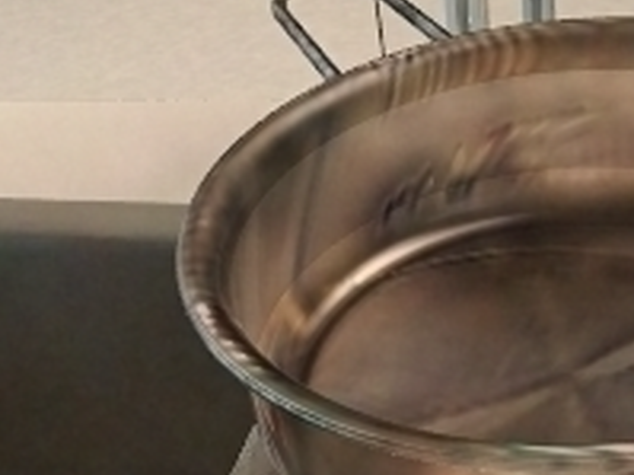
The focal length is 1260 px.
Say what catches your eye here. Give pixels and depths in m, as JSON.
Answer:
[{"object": "silver metal pot", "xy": [504, 253], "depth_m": 0.199}]

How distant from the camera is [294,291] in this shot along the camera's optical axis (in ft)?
0.621

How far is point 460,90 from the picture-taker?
0.645ft

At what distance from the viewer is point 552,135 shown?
20.2 centimetres

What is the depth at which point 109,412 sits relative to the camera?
0.250 meters

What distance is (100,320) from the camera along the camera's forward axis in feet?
0.777

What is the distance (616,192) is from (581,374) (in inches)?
1.69

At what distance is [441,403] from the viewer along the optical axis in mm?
171

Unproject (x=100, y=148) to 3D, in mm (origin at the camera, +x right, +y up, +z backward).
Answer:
(-45, 18, -264)

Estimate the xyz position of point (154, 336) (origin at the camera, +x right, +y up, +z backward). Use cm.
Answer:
(-3.0, -1.9, -23.5)

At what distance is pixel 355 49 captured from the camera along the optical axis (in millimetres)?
1924

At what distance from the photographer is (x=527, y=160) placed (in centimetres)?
20.5
